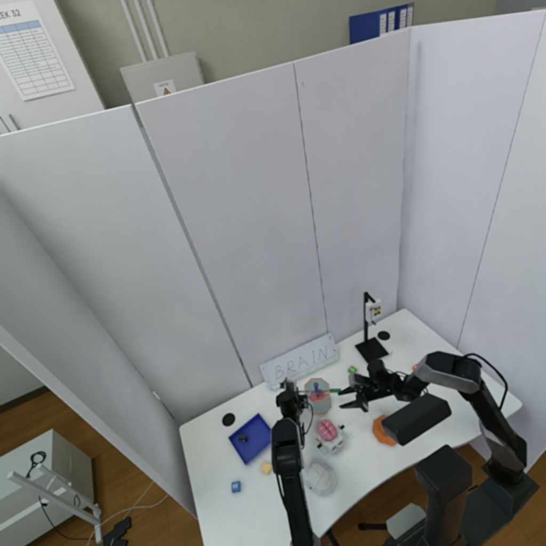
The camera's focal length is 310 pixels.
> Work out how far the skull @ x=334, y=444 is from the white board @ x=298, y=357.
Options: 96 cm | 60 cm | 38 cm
38 cm
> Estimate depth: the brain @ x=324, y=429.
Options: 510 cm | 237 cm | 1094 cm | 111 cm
111 cm
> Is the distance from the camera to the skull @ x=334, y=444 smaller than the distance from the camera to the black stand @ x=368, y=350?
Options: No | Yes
Yes
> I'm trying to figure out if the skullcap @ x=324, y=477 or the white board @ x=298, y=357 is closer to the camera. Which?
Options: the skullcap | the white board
the skullcap
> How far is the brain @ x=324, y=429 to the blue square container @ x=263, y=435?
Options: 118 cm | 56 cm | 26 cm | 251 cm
26 cm
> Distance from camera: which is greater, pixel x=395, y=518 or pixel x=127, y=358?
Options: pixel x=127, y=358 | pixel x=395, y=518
pixel x=127, y=358
